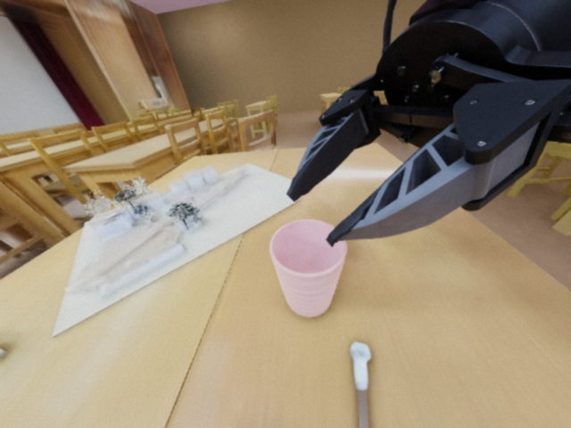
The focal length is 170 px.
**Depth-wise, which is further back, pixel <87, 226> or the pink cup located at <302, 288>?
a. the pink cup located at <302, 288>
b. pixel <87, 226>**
b. pixel <87, 226>

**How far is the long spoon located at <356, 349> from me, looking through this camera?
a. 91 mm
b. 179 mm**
b. 179 mm

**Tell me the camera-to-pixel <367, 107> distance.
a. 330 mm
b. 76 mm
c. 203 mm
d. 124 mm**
d. 124 mm

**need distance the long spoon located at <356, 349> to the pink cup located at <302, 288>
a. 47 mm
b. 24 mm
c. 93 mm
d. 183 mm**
c. 93 mm

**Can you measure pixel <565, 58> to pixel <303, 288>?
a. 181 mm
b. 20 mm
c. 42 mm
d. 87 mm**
a. 181 mm

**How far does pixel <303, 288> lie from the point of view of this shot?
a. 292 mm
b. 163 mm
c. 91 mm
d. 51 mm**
b. 163 mm

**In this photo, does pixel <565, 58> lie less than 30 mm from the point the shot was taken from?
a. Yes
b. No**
b. No

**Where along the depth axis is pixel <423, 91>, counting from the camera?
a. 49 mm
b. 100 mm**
b. 100 mm

